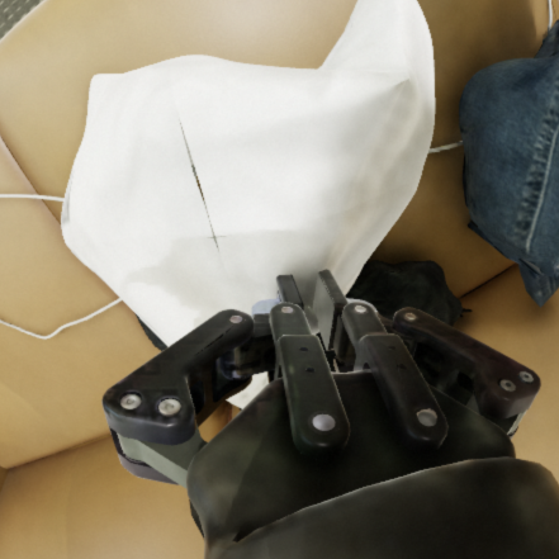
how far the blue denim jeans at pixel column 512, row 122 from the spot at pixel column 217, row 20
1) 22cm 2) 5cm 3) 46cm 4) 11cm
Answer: 1
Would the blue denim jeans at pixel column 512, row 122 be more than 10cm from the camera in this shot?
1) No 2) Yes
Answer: 2
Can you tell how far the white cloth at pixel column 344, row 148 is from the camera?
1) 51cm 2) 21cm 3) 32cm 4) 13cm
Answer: 4
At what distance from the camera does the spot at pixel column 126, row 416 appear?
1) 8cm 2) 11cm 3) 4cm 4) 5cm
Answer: 1
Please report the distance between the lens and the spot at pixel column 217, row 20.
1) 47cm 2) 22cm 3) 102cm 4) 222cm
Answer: 2
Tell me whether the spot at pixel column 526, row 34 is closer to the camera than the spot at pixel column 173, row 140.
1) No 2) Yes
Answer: 1
